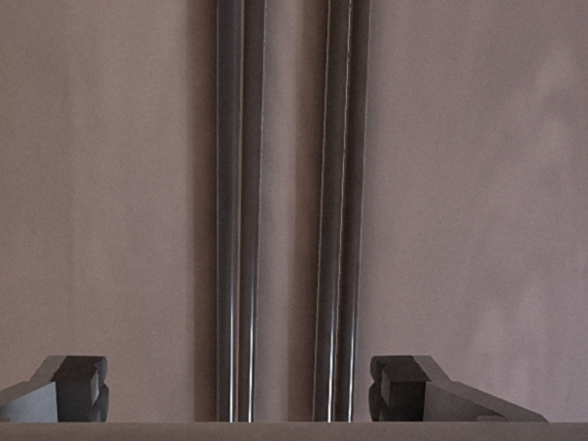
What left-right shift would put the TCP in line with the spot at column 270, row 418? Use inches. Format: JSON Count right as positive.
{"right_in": 0.7}
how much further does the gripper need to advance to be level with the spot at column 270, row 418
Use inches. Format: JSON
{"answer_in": 4.8}
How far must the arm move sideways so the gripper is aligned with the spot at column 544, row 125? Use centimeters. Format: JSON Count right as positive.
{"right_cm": 14.4}
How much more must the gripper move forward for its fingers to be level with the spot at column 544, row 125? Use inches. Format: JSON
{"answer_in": 4.9}
